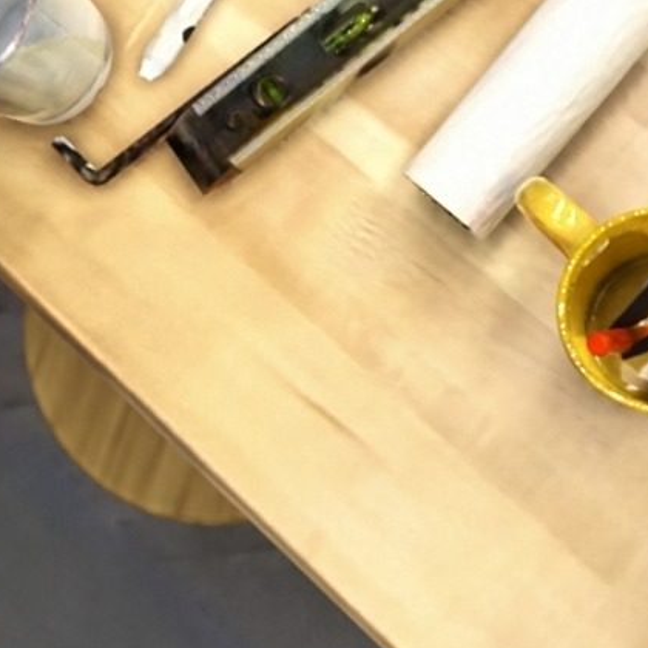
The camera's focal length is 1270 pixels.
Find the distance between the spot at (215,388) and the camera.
0.684 metres.
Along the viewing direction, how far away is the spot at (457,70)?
0.665 metres.
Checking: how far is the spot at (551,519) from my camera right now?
0.633 metres.
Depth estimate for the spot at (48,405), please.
1.053 metres.
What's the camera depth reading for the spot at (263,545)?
1.684 metres.
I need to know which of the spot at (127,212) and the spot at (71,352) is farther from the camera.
The spot at (71,352).
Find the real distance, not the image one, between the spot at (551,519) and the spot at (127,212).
0.282 metres.
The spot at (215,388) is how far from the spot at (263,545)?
1.033 metres.
